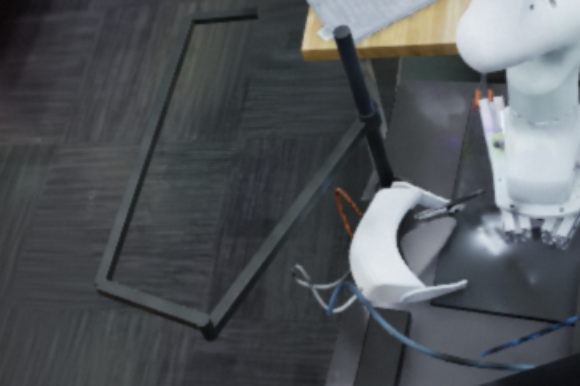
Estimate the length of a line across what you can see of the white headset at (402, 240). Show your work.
Real span ≈ 22.4 cm
Edges: (392, 183), (413, 302)
Apparent span = sqrt((413 - 392)^2 + (302 - 183)^2) = 121 px
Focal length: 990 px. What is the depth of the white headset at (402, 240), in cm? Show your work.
Depth = focal length * real span / apparent span = 990 * 22.4 / 121 = 183.3 cm
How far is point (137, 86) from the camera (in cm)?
335.4
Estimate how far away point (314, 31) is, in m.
2.231
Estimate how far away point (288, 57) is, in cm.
322.6
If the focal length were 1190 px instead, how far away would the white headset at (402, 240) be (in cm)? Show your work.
Depth = focal length * real span / apparent span = 1190 * 22.4 / 121 = 220.3 cm
